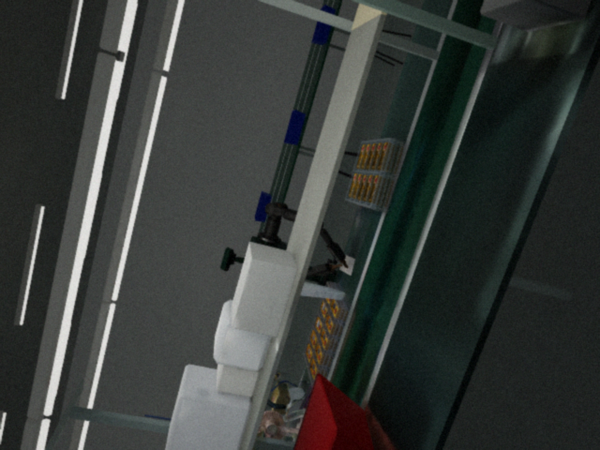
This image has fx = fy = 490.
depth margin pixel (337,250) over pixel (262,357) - 1.5 ft
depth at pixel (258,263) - 6.6 ft
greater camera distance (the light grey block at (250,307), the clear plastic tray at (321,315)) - the clear plastic tray
